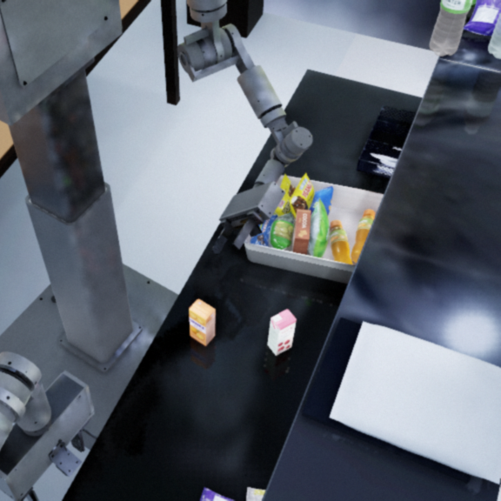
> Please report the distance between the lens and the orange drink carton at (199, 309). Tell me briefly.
5.3 feet.
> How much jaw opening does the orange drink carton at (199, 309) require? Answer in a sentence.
That'd be about 0.2 feet.
